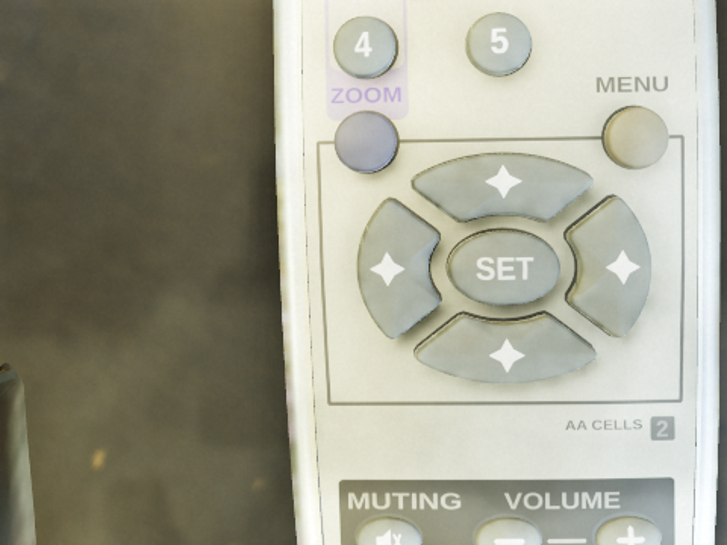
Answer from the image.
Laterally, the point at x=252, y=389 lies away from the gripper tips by 26 mm to the left.
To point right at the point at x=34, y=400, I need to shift 53 mm to the left and 0 mm up.
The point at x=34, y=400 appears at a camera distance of 138 mm.
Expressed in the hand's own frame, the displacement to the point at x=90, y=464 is 46 mm to the left, 7 mm down and 12 mm forward.
